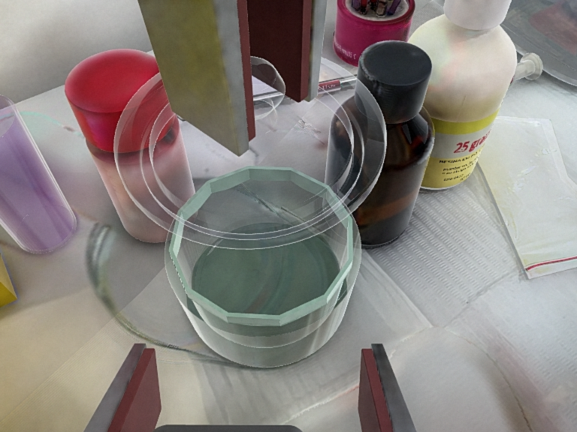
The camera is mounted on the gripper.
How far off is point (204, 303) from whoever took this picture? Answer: approximately 16.6 cm
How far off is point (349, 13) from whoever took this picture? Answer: approximately 28.3 cm
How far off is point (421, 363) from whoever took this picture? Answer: approximately 19.8 cm
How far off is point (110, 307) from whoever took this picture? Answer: approximately 21.3 cm
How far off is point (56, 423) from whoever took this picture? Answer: approximately 18.6 cm
